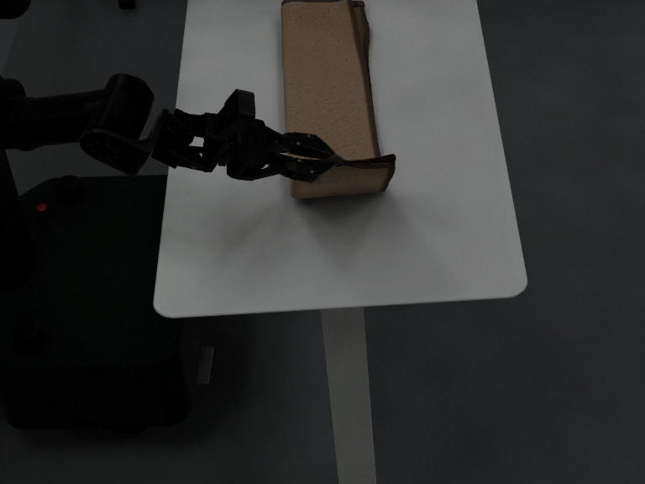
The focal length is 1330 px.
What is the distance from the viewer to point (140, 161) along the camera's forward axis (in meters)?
1.93

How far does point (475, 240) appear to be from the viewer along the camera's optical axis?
2.19 meters

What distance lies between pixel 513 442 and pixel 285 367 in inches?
21.90

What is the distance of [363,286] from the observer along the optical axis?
6.992 ft

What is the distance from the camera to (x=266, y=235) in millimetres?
2239

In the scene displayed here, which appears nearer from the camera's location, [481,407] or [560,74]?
[481,407]

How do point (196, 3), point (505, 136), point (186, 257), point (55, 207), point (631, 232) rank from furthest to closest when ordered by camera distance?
point (505, 136) > point (631, 232) > point (55, 207) > point (196, 3) > point (186, 257)

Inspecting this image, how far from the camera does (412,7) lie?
2.72 meters

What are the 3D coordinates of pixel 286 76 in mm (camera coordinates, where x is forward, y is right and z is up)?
(2533, -68, 314)

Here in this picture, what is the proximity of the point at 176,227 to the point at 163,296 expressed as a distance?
6.55 inches

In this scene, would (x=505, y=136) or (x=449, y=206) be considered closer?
(x=449, y=206)

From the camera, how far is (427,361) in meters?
3.06

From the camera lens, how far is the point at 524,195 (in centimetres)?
348.2

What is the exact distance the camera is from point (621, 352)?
304.8cm

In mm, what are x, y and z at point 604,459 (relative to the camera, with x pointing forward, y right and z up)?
(2824, 598, -460)

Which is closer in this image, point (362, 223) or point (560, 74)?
point (362, 223)

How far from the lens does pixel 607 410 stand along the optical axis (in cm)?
292.3

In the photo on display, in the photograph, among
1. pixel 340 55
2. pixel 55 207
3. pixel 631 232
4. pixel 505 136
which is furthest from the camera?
pixel 505 136

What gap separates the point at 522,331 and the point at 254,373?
25.02 inches

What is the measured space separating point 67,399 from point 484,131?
1.04 m

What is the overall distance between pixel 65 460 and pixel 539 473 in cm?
102.7

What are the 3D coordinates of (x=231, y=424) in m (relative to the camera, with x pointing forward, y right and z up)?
(2.961, -0.203, -0.406)

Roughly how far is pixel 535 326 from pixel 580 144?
71.2 cm
